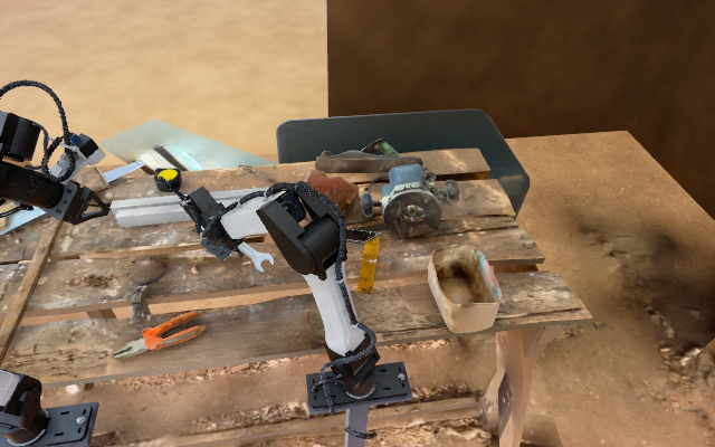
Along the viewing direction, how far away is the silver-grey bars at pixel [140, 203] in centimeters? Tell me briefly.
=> 127.2cm.
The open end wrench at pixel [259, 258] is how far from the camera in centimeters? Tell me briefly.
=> Its depth is about 114.5cm.
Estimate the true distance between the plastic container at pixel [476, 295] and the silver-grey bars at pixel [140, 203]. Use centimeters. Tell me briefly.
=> About 92.6cm, straight-line.
